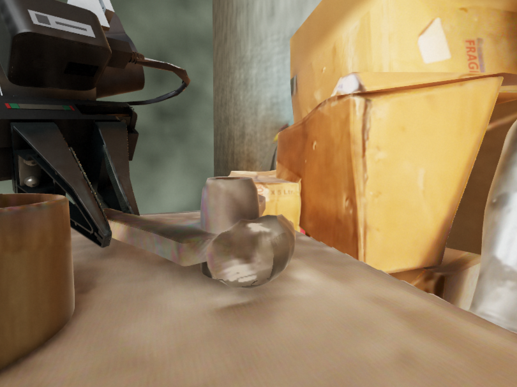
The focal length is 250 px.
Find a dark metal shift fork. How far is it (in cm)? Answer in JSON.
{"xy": [225, 251], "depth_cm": 10.4}
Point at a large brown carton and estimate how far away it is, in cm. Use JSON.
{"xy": [352, 179], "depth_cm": 53.6}
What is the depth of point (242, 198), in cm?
12.4
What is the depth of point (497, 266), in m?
0.441
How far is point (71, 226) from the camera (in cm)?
16.7
